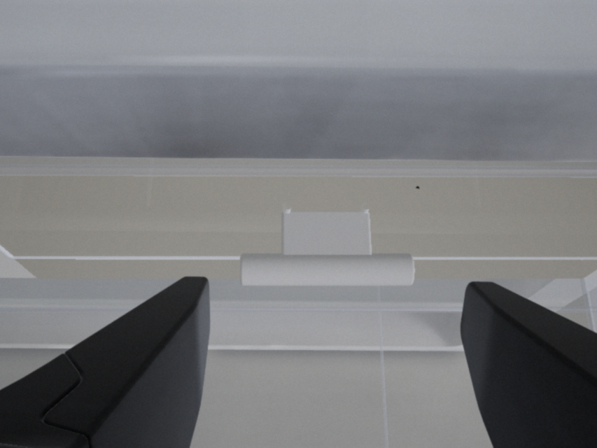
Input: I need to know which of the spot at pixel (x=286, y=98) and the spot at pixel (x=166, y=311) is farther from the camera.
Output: It would be the spot at pixel (x=166, y=311).
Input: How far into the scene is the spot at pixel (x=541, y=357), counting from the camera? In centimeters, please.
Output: 8.1 centimetres.
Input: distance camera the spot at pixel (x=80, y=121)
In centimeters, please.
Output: I'd say 6.4 centimetres.
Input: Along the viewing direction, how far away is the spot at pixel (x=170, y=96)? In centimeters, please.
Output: 6.0 centimetres.
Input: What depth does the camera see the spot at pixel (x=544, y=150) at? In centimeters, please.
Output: Around 7.0 centimetres.
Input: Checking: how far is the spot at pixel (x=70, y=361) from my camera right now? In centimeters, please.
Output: It's about 7.1 centimetres away.
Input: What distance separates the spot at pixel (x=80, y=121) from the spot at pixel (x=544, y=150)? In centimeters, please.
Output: I'd say 4.9 centimetres.
